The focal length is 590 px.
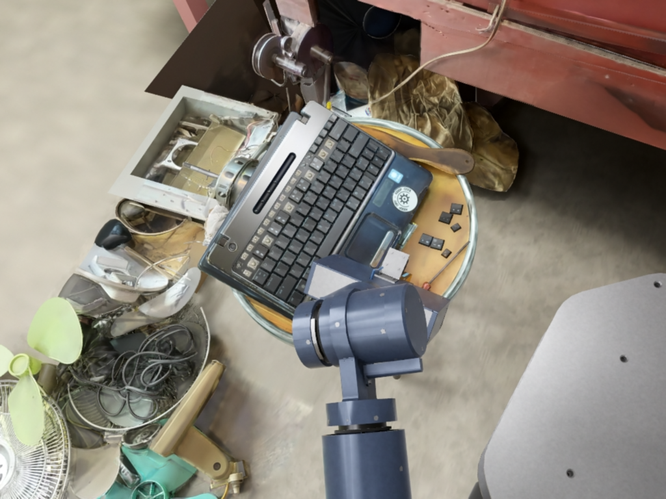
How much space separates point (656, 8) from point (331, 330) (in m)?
0.69

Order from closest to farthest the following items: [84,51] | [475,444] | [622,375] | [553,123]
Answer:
1. [622,375]
2. [475,444]
3. [553,123]
4. [84,51]

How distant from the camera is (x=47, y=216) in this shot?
1705 mm

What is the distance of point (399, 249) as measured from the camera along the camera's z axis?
2.865 ft

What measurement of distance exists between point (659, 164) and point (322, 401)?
102.1cm

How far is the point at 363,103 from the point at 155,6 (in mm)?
915

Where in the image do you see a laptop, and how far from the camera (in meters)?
[386, 190], 0.863 meters

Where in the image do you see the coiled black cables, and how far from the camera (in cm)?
(149, 363), 136.5 cm

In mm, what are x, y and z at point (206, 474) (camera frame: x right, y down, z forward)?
(-274, 489, 1277)

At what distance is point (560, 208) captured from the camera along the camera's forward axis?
146.7 cm

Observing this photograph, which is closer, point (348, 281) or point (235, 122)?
point (348, 281)

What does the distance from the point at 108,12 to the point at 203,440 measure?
151.7 centimetres

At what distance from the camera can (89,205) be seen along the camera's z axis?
1.70m

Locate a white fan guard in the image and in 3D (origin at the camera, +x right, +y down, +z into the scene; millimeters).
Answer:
[29, 472], at (-707, 519, 1371)

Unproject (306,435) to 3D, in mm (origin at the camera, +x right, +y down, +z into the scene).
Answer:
(-61, 422, 1333)

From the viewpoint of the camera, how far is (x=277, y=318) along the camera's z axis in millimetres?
860

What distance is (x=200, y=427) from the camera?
1.38 meters

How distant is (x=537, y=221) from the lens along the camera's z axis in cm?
146.2

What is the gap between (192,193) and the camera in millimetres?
1450

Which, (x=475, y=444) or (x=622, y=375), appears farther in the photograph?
(x=475, y=444)
